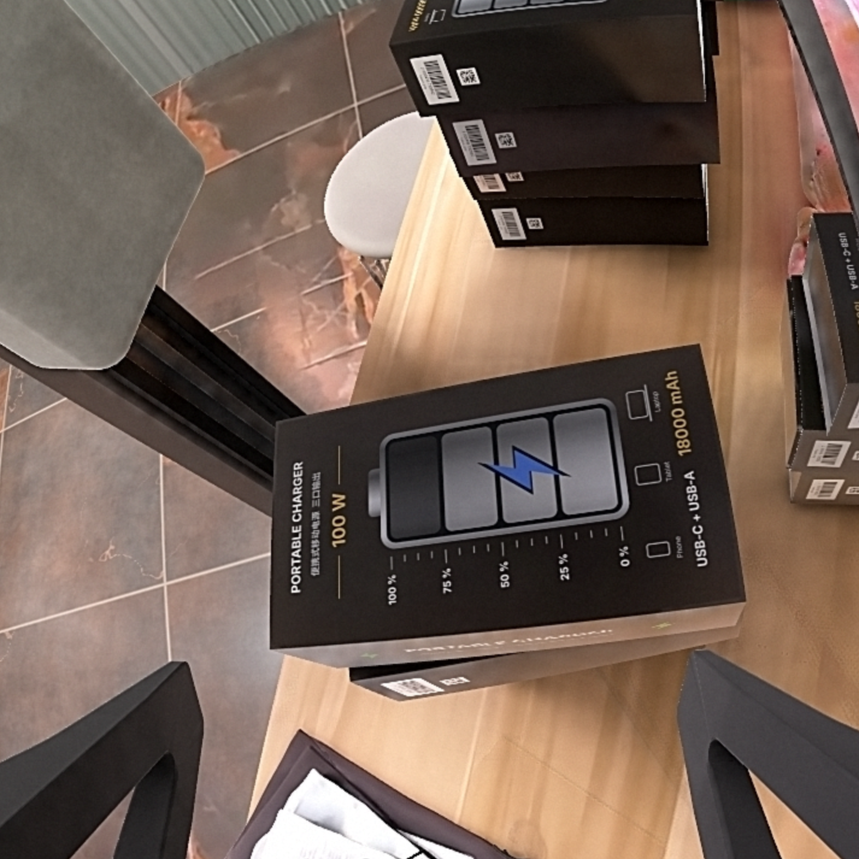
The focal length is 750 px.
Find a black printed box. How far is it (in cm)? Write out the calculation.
Pixel: (505, 537)
Edges: (271, 548), (727, 483)
Size in pixels = √((727 − 271)² + (548 − 483)²) = 461 px
Real size ≈ 17.9 cm
Distance from the camera = focal length × real size / size in pixels = 750 × 17.9 / 461 = 29.1 cm
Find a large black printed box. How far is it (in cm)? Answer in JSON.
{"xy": [536, 51], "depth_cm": 36.6}
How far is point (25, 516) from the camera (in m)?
1.75
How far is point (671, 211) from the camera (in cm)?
51.9
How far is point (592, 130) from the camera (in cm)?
42.5
